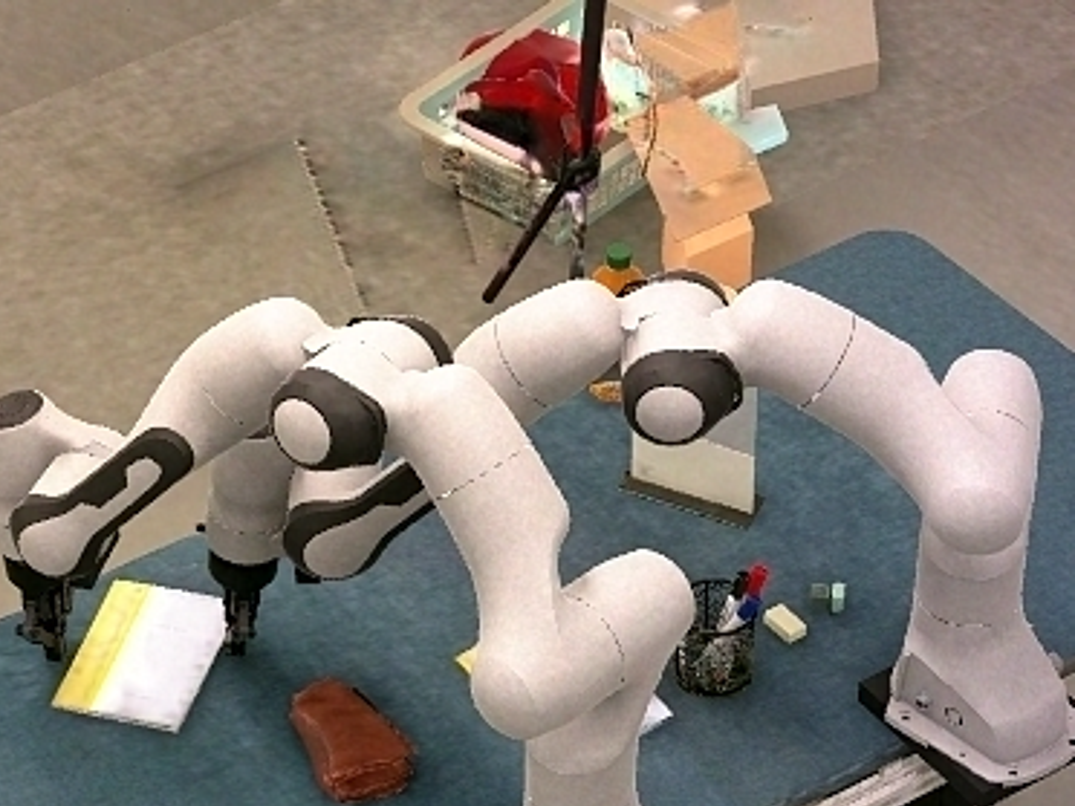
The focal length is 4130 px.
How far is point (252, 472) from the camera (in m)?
4.26
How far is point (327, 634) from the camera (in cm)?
452.6
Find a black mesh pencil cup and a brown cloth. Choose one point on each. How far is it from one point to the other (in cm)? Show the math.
Black mesh pencil cup: pixel (732, 683), depth ≈ 442.5 cm
Brown cloth: pixel (345, 720), depth ≈ 439.4 cm
Difference across the image ≈ 41.7 cm
Depth difference = 442.5 - 439.4 = 3.1 cm
Distance = √(difference across the image² + depth difference²) = √(41.7² + 3.1²) = 41.8 cm
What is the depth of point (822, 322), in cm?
409.2
